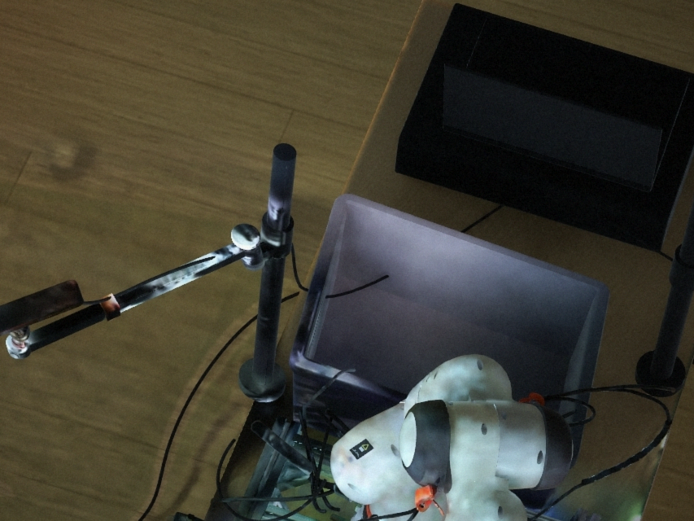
1. What's the range from the camera to the spot at pixel <124, 403>?
A. 5.57 m
B. 10.34 m
C. 3.00 m
A. 5.57 m
2. Can you tell how far the spot at pixel <491, 427> is from the camera?
A. 2.31 m
B. 3.86 m
B. 3.86 m
3. Can you tell if the spot at pixel <58, 212> is closer to the camera than the spot at pixel <456, 125>?
A. No
B. Yes
A. No
4. What depth does the camera see the spot at pixel <562, 137> at?
A. 1.26 m
B. 3.06 m
C. 1.96 m
D. 4.77 m
D. 4.77 m
5. Which lies at the greater depth: the spot at pixel <425, 436> or the spot at pixel <167, 358>?
A. the spot at pixel <167, 358>
B. the spot at pixel <425, 436>
A. the spot at pixel <167, 358>
6. what's the real distance the spot at pixel <58, 212> to the spot at pixel <124, 403>
A. 0.83 m
B. 0.44 m
C. 0.24 m
B. 0.44 m
